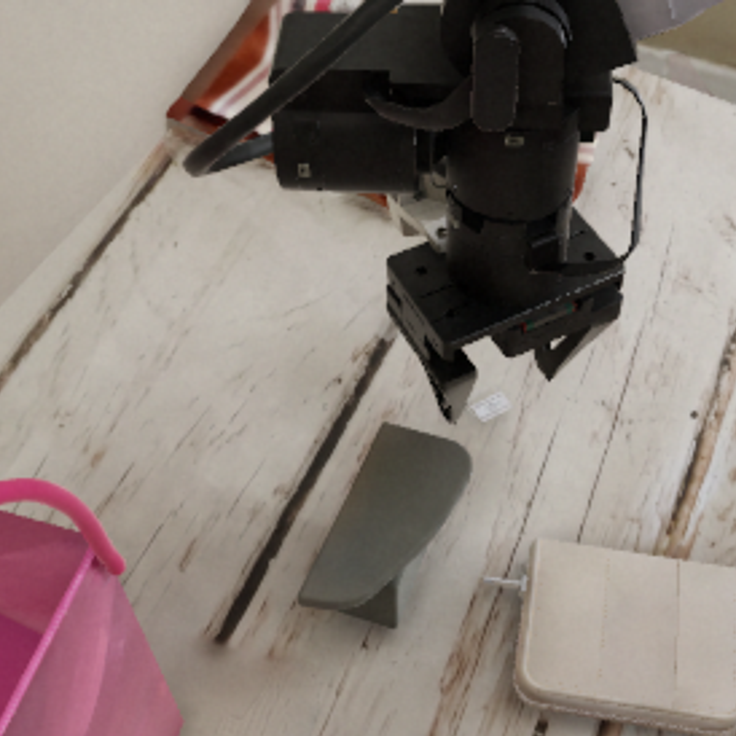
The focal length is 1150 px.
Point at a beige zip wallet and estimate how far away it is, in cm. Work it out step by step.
Position in the image: (619, 646)
Opposite edges: (600, 719), (626, 551)
Apparent size = √((626 − 600)² + (719 − 551)²) = 170 px
True size ≈ 9.1 cm
Depth = focal length × true size / apparent size = 1150 × 9.1 / 170 = 61.6 cm
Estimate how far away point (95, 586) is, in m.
0.416
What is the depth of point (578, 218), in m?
0.570
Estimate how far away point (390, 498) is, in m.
0.571
